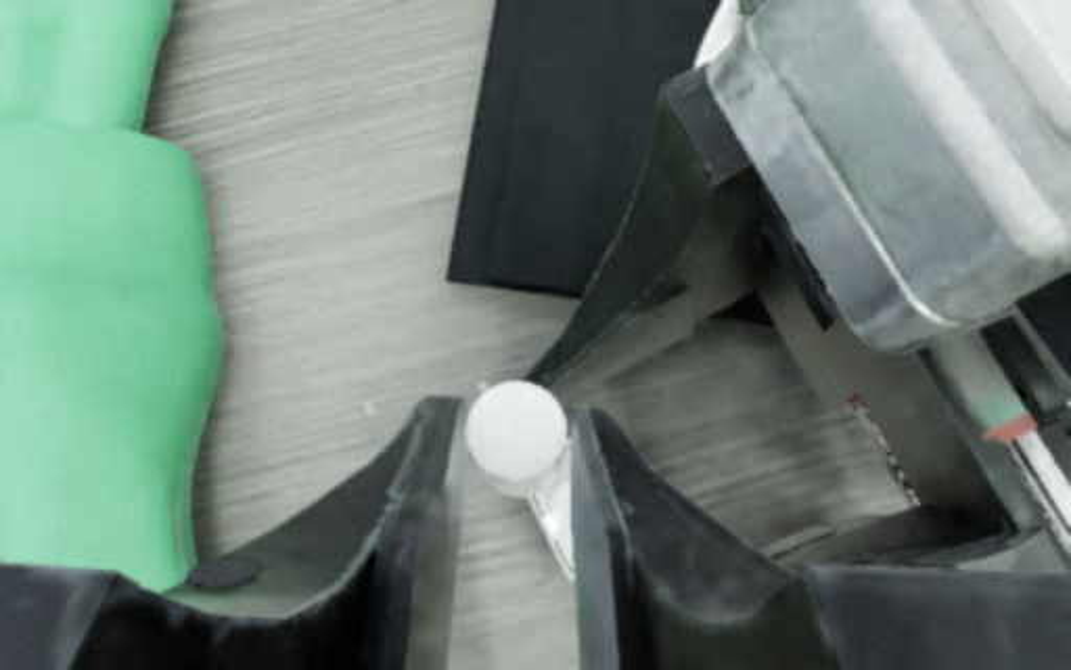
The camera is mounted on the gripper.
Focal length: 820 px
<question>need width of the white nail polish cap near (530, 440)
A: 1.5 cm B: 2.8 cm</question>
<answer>A</answer>
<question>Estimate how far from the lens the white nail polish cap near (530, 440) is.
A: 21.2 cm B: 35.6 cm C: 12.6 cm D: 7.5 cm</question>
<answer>C</answer>
